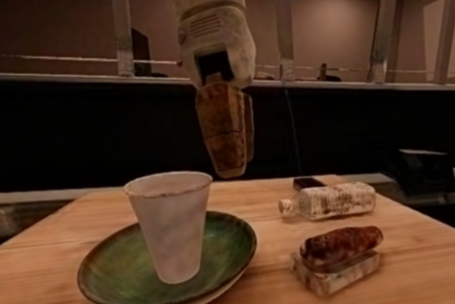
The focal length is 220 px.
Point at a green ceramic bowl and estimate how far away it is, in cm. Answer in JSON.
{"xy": [131, 280], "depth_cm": 27.7}
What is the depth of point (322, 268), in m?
0.27
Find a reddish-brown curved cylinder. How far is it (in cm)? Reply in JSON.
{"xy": [344, 241], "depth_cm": 27.4}
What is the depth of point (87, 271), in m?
0.25
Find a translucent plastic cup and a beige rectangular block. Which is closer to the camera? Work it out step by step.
Translucent plastic cup: at (169, 219), depth: about 23.7 cm
Beige rectangular block: at (315, 280), depth: about 26.1 cm
Compare the depths: 23.7 < 26.1
Closer to the camera: translucent plastic cup
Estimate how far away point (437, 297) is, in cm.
25.4
